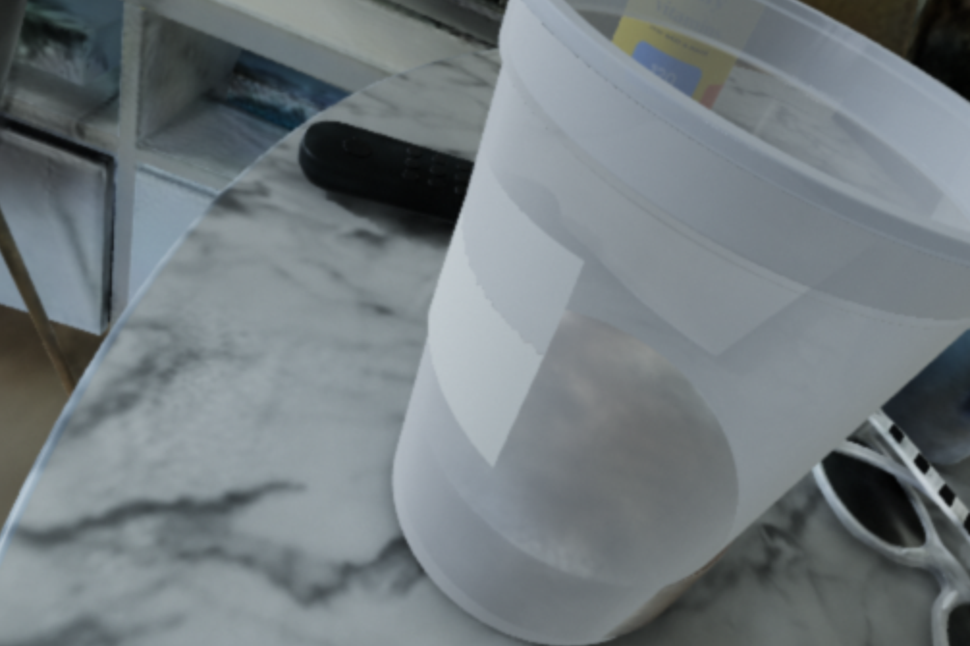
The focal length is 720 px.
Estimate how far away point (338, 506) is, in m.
0.184
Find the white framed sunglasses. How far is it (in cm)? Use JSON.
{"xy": [901, 525], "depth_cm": 25.6}
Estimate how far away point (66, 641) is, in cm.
14.0
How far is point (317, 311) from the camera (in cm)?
23.2
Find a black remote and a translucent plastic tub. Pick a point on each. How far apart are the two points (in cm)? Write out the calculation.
Black remote: pixel (436, 189), depth ≈ 28.6 cm
Translucent plastic tub: pixel (699, 139), depth ≈ 8.9 cm
Gap across the image ≈ 7.1 cm
Depth gap = 28.6 - 8.9 = 19.7 cm
Distance = √(gap across the image² + depth gap²) = √(7.1² + 19.7²) = 20.9 cm
